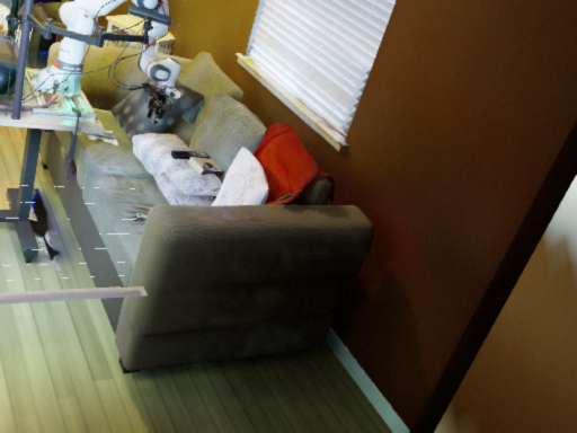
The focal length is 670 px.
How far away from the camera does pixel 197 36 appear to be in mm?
4837

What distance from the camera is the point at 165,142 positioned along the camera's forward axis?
11.288 feet

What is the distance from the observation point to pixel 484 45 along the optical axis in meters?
2.597

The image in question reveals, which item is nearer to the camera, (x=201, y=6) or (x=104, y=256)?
(x=104, y=256)

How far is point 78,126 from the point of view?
296.6 cm

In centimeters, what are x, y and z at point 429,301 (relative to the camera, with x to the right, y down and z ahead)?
(60.3, 36.2, 283.3)

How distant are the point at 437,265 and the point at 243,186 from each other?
91.4 cm

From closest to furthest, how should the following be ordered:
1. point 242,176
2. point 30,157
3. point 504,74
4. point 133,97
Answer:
point 504,74 → point 242,176 → point 30,157 → point 133,97

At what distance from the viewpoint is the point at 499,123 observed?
2.529 m

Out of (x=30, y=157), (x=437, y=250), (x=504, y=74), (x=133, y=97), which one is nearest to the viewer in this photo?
(x=504, y=74)

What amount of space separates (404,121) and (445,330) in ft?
3.075

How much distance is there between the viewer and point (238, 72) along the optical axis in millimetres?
4306

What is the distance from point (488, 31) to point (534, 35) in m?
0.221

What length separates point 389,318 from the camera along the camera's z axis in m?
3.051

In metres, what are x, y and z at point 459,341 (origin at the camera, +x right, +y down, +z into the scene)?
(0.691, 0.504, 2.692)

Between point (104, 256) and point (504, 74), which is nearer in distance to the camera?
point (504, 74)

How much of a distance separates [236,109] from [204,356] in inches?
52.29

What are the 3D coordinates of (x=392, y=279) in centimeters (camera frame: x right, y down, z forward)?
(47.5, 28.5, 303.4)

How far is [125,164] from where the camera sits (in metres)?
3.433

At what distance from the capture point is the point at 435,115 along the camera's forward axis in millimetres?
2814

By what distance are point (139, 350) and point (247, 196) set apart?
79.4cm

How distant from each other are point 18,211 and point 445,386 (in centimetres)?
223.6

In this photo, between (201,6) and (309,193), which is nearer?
(309,193)
